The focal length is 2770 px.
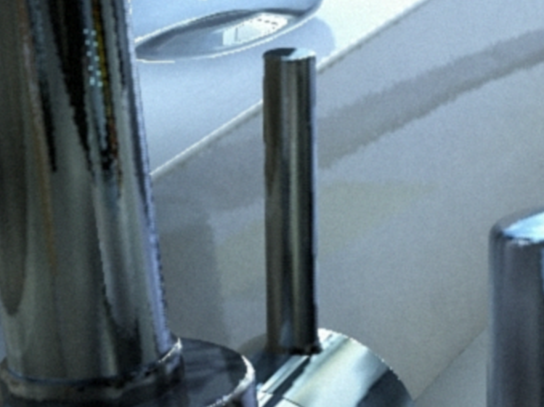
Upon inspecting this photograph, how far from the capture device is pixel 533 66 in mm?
852

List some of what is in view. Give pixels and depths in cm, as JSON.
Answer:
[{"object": "faucet handle", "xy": [320, 374], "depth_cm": 53.0}]

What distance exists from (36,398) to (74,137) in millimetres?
44

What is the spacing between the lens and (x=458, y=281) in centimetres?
79.0

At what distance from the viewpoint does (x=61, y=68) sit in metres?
0.432

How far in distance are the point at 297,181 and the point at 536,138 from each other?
1.107ft

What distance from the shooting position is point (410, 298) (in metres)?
0.755

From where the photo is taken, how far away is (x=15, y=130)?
43.6 centimetres

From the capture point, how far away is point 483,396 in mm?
755

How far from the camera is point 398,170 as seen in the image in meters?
0.748

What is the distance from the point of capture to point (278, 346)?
1.759ft

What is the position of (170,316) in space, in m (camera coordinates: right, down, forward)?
(-0.023, 0.025, 0.619)

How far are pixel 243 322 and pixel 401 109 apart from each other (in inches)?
4.60

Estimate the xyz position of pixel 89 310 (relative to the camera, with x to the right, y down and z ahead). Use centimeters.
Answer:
(-2.9, 1.7, 44.2)
